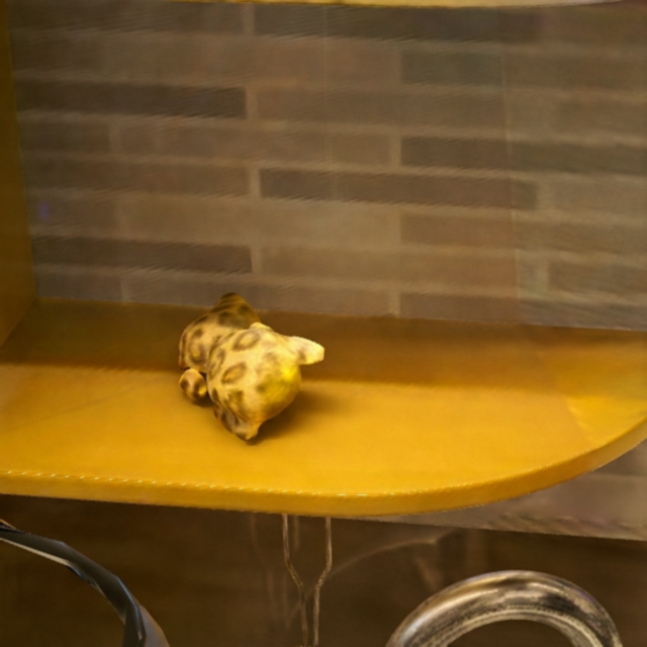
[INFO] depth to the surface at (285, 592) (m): 0.777
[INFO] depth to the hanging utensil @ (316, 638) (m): 0.713
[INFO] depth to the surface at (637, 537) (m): 0.706
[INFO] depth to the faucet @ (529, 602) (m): 0.604
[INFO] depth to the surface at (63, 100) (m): 0.656
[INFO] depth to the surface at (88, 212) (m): 0.677
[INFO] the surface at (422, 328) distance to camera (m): 0.666
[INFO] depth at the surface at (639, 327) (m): 0.662
